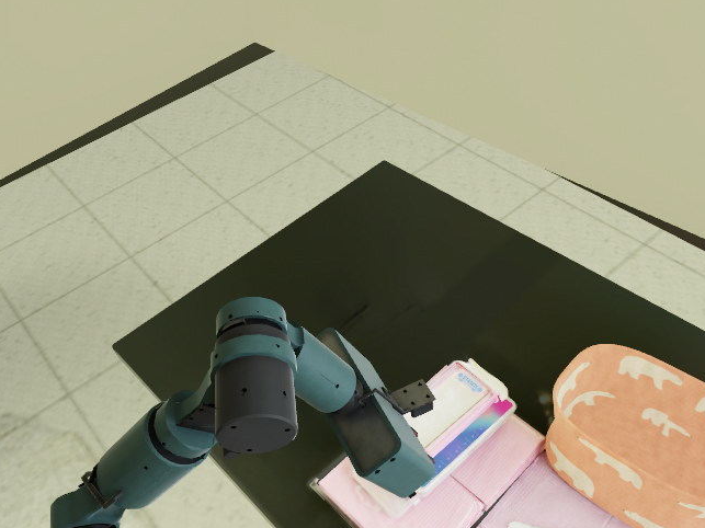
Operator: distance point <512, 402> and the pink box at pixel <498, 389>
Report lengths in centimetres.
Robot: Close to 2.4 centimetres.
Operator: How far away from the viewer does point <555, 523> sit in centimetres?
Robot: Point <555, 523> sits about 75.9 centimetres away.
Operator: Between point <276, 335> and the blue lidded plastic box at pixel <454, 449>, which is nearer the lens?
Robot: Looks like point <276, 335>.
Operator: Out of point <512, 402> and point <273, 437>, which is closer in?
Robot: That's point <273, 437>.
Operator: What distance is the pink box at pixel <498, 389> from the camera at in centimetres?
Robot: The pink box at pixel <498, 389> sits about 81.0 centimetres away.
Operator: Let me know the depth of point <548, 527>. Report lengths in centimetres.
Robot: Its depth is about 75.7 centimetres.
Operator: How far from the blue lidded plastic box at pixel <454, 449> is point <555, 523> in centimetres?
Robot: Straight line: 14.2 centimetres.
Operator: From the camera, how far is the orange bear bag at pixel <689, 454> in centimetres?
Robot: Somewhere near 79.2 centimetres.
